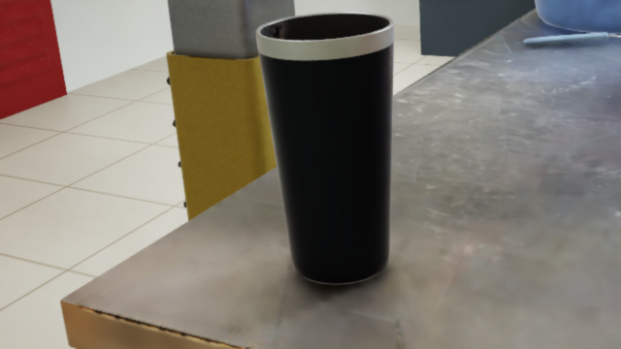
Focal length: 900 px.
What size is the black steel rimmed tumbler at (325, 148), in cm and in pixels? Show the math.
Real size ≈ 18.5 cm
Endpoints: (325, 12), (325, 284)
Apparent size = 284 - 12 = 272 px
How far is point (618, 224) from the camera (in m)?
0.666
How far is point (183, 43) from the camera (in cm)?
131.7
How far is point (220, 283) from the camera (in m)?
0.625
